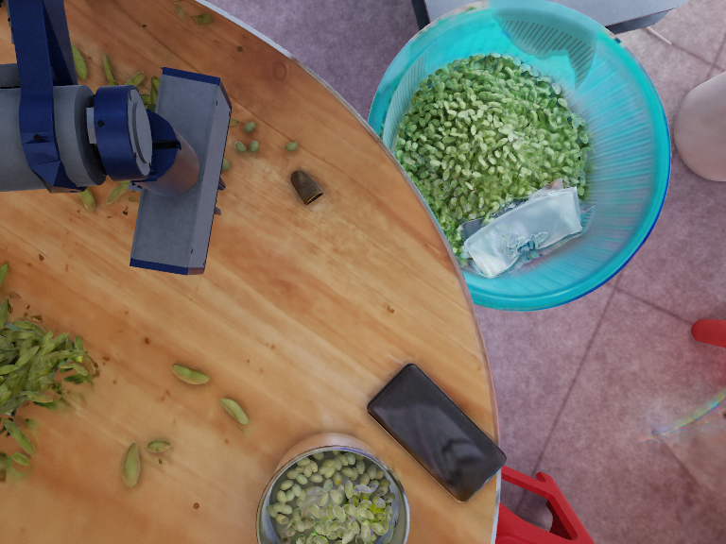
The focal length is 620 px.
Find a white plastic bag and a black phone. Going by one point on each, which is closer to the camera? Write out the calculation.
White plastic bag: at (560, 205), depth ≈ 95.0 cm
Black phone: at (426, 432), depth ≈ 69.5 cm
Compare the depths: 69.5 < 95.0
Closer: black phone
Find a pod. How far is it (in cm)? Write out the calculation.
Position in the image: (129, 466)
Opposite edges: (130, 443), (130, 487)
Span in pixels = 487 - 443 = 44 px
Physical span ≈ 4.6 cm
Depth = focal length * physical span / span in pixels = 620 * 4.6 / 44 = 64.8 cm
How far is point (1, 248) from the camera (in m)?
0.660
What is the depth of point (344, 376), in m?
0.696
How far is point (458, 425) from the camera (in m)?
0.698
